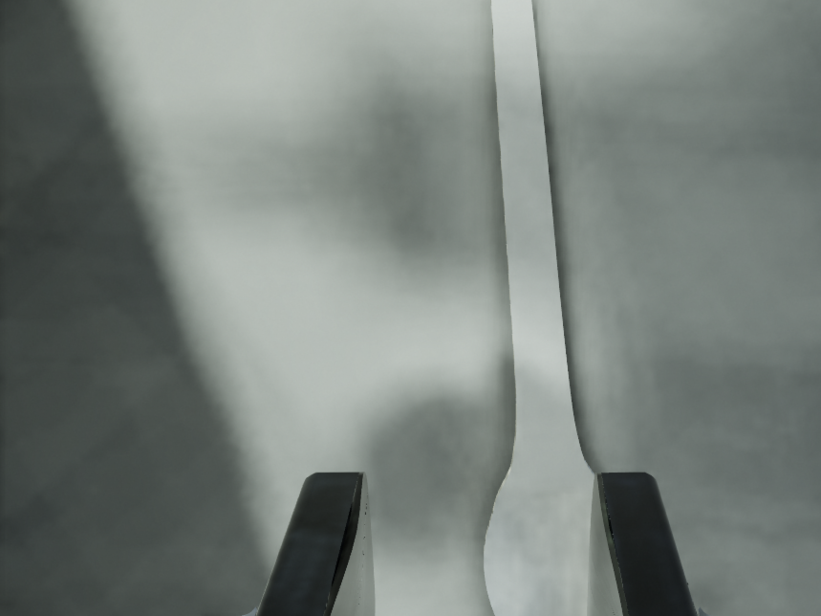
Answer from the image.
Estimate the sideways and vertical offset of the white spoon seen at (550, 585) from the gripper's line of sight. A rough figure will do. Go 2 centimeters right and 7 centimeters down.
how far to the point at (216, 265) from the fingertips
A rough figure will do. approx 12 centimeters
What's the straight-line gap from fingertip to the point at (2, 531)? A rough figure will do. Distance is 18 centimeters.
By how much should the gripper move forward to bring its tips level with the white spoon seen at (550, 585)? A rough figure will do. Close to 10 centimeters.
